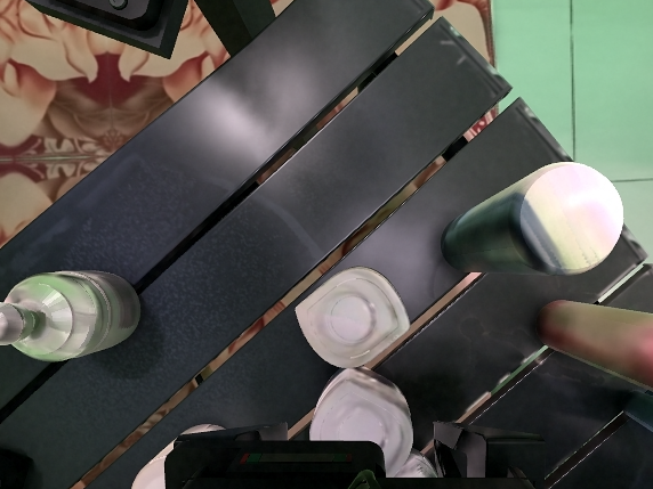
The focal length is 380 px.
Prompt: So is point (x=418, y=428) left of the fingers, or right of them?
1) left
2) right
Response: 2

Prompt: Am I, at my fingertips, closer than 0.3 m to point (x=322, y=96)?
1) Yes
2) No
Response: 1

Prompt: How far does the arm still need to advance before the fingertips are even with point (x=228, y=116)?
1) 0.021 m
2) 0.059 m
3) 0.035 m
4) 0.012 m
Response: 3

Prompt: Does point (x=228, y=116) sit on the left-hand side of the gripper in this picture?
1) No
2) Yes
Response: 2

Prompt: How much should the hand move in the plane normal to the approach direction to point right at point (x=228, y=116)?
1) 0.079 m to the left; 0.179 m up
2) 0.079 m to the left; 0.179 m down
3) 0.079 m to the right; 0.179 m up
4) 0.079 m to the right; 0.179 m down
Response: 1

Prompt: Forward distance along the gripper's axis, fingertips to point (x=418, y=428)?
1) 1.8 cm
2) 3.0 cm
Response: 2

